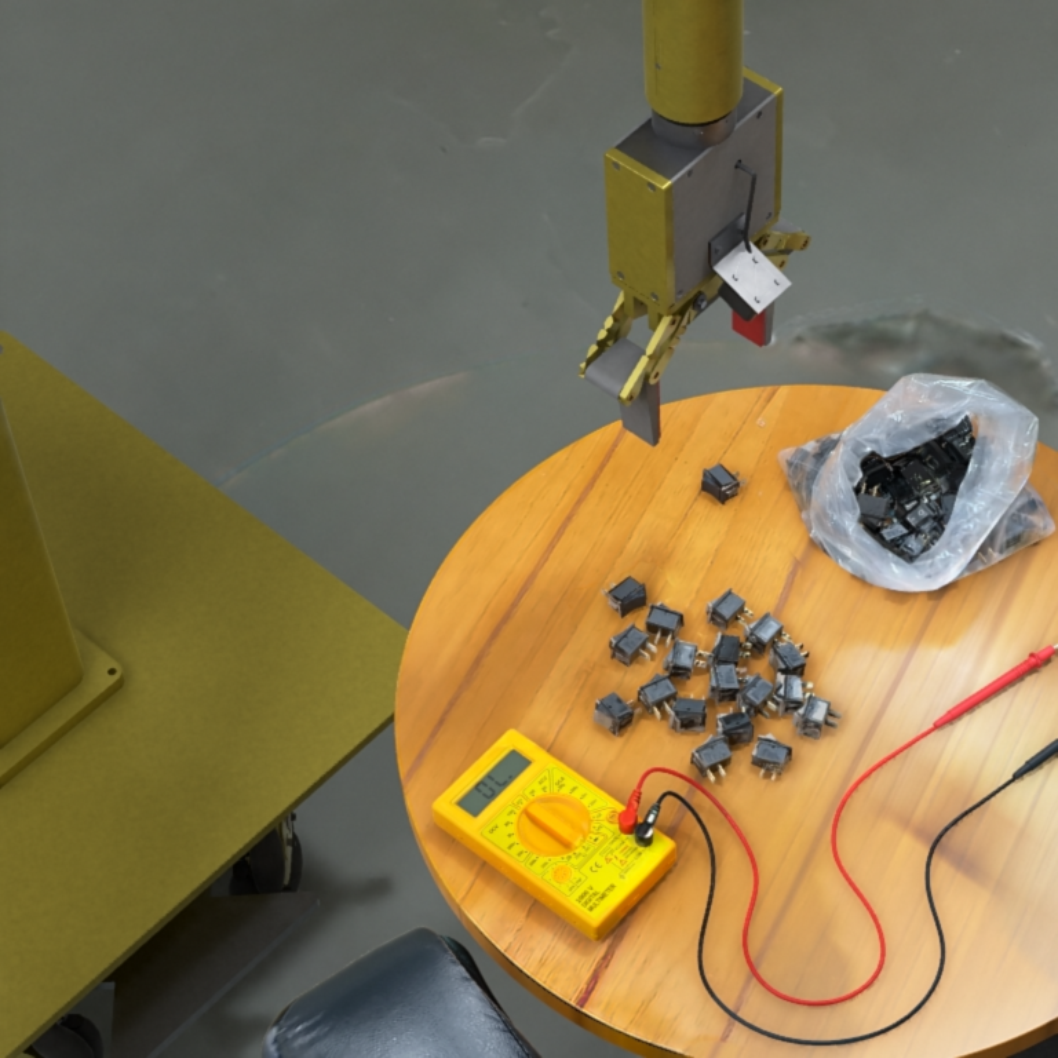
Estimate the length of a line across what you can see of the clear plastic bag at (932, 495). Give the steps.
True span ≈ 12.0 cm
Endpoints: (883, 395), (972, 574)
Span in pixels = sqrt((972 - 883)^2 + (574 - 395)^2) = 200 px
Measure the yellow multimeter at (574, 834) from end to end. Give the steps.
True span ≈ 12.4 cm
Endpoints: (476, 761), (648, 889)
Span in pixels = sqrt((648 - 476)^2 + (889 - 761)^2) = 214 px
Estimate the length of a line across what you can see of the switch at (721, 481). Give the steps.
True span ≈ 2.6 cm
Endpoints: (704, 469), (738, 494)
Span in pixels = sqrt((738 - 704)^2 + (494 - 469)^2) = 42 px
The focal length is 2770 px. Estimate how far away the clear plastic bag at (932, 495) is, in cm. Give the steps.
Depth = focal length * true span / span in pixels = 2770 * 12.0 / 200 = 166.2 cm
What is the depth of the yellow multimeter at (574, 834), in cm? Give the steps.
Depth = focal length * true span / span in pixels = 2770 * 12.4 / 214 = 160.5 cm
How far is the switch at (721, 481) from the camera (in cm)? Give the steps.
Depth = focal length * true span / span in pixels = 2770 * 2.6 / 42 = 171.5 cm
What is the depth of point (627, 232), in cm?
139.5
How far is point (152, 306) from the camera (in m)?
2.603
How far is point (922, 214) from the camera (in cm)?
262.5
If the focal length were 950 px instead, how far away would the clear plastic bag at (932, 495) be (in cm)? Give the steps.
Depth = focal length * true span / span in pixels = 950 * 12.0 / 200 = 57.0 cm
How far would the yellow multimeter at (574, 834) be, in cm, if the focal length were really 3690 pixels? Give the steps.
Depth = focal length * true span / span in pixels = 3690 * 12.4 / 214 = 213.8 cm
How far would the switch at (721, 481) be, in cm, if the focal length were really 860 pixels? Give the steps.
Depth = focal length * true span / span in pixels = 860 * 2.6 / 42 = 53.2 cm
